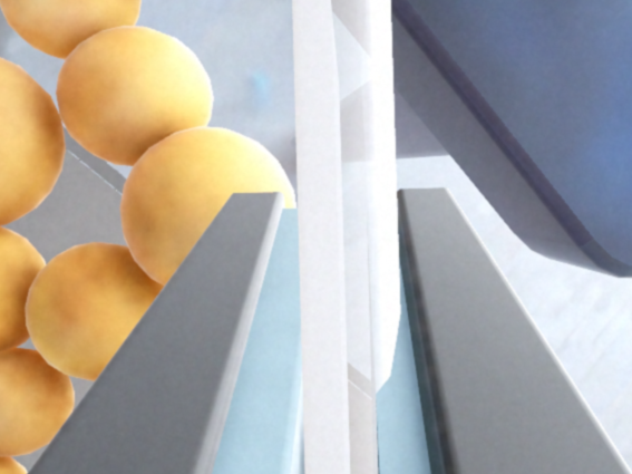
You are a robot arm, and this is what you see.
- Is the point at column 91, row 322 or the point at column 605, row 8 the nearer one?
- the point at column 91, row 322
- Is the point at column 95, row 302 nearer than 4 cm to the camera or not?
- nope
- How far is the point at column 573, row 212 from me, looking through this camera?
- about 26.4 cm
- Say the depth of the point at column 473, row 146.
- about 28.4 cm
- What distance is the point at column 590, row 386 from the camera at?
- about 105.0 cm
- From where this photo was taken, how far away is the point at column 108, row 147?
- about 11.3 cm
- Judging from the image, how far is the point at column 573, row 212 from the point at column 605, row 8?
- about 6.7 cm
